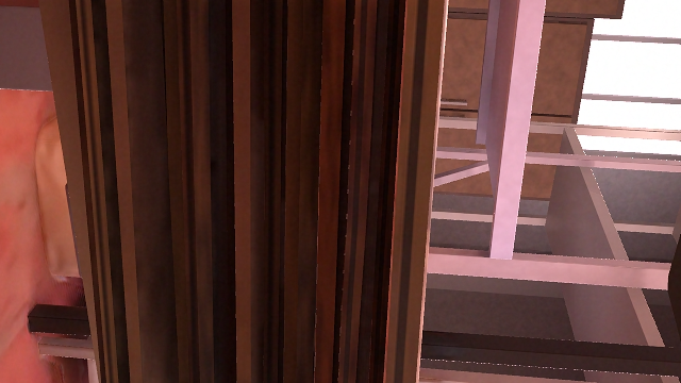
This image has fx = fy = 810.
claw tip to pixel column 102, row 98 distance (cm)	7.0
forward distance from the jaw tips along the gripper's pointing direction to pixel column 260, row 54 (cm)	4.4
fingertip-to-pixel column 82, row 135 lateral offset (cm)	left by 3.8
